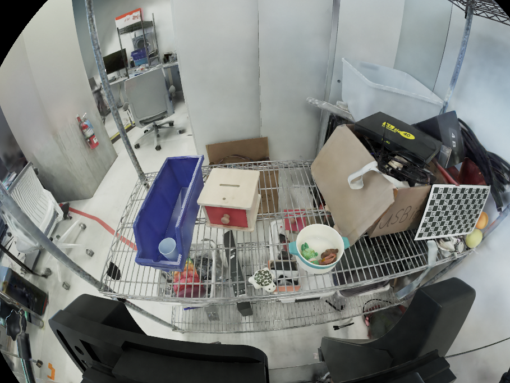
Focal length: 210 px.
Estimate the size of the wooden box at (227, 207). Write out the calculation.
Real size ≈ 18.1 cm
Edges: (225, 229), (232, 169)
Size in pixels = √((232 − 225)² + (229 − 169)²) = 60 px
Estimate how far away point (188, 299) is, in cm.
46.9
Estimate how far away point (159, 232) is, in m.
0.568
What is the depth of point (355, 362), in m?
0.077
